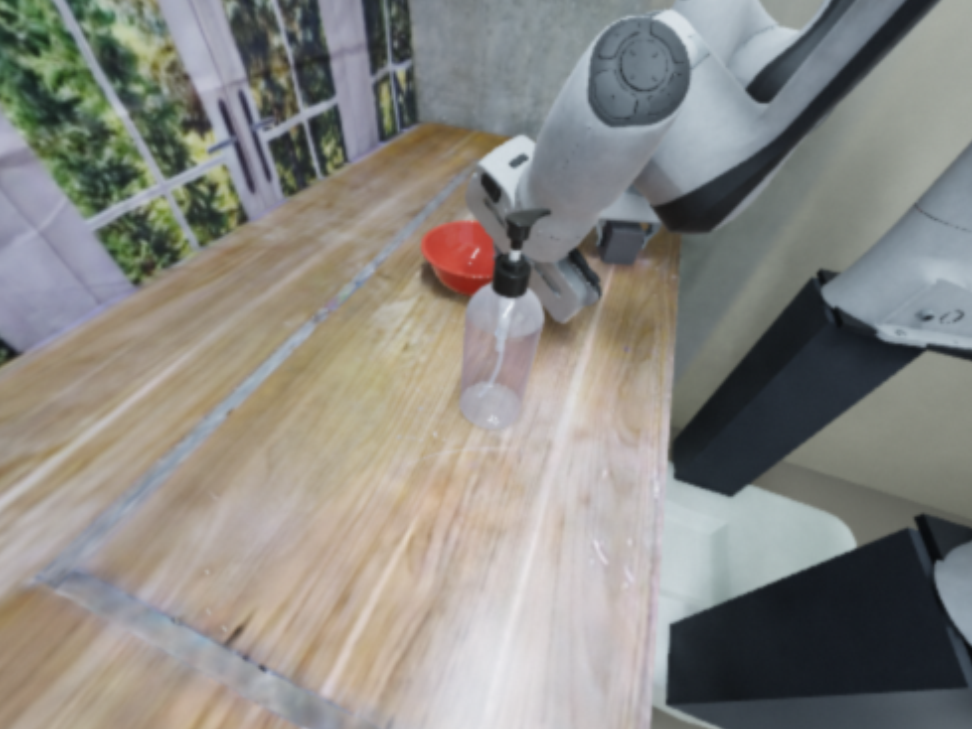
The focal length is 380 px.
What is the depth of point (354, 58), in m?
0.802
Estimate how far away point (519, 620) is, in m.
0.302
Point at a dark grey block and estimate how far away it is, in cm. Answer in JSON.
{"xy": [633, 233], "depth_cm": 60.6}
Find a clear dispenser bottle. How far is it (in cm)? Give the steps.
Position in the image: (511, 346)
Opposite edges: (463, 353), (534, 361)
Size in the image = sqrt((534 - 463)**2 + (361 - 353)**2) = 71 px
True size ~ 6.6 cm
Depth = focal length * true size / size in the image = 380 * 6.6 / 71 = 35.3 cm
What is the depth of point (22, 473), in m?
0.354
